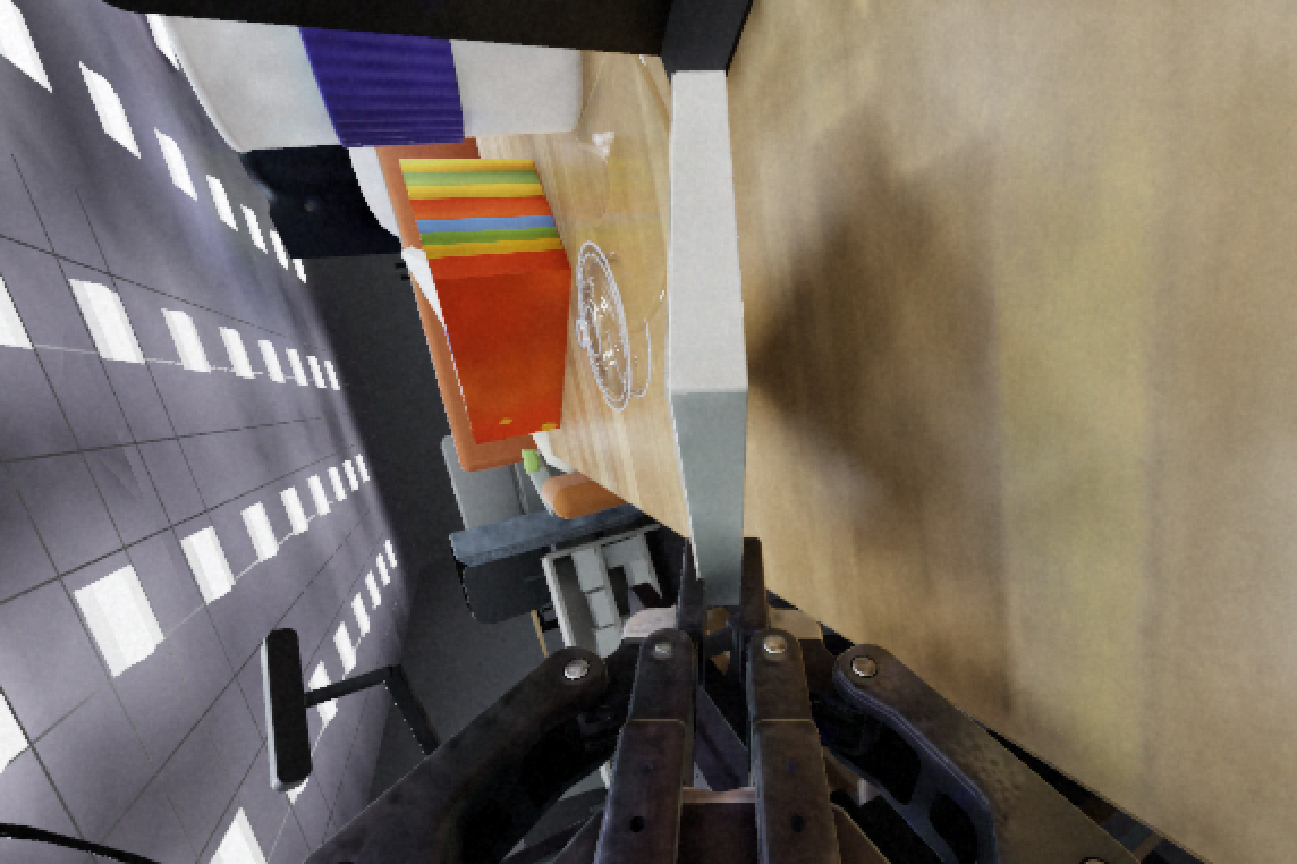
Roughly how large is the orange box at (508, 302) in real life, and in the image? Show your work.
Physical size ~ 27.2 cm
Edge pixels: (470, 158), (542, 430)
Size in pixels = sqrt((542 - 470)**2 + (430 - 158)**2) = 281 px
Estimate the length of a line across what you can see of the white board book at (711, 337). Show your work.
Physical size ~ 1.2 cm
Edge pixels: (664, 337), (746, 337)
Size in pixels = 746 - 664 = 82 px
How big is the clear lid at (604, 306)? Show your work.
Physical size ~ 8.8 cm
Edge pixels: (585, 243), (632, 396)
Size in pixels = sqrt((632 - 585)**2 + (396 - 243)**2) = 160 px
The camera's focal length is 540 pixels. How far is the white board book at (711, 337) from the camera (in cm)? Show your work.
Distance from the camera = focal length * physical size / size in pixels = 540 * 1.2 / 82 = 7.9 cm
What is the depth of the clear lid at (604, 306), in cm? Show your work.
Distance from the camera = focal length * physical size / size in pixels = 540 * 8.8 / 160 = 29.7 cm
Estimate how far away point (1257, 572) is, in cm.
7.9
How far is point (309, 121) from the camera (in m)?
0.243
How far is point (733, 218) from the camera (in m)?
0.091
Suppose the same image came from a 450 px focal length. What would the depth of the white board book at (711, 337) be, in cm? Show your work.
Distance from the camera = focal length * physical size / size in pixels = 450 * 1.2 / 82 = 6.6 cm
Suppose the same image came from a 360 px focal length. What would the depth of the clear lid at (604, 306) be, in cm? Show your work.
Distance from the camera = focal length * physical size / size in pixels = 360 * 8.8 / 160 = 19.8 cm
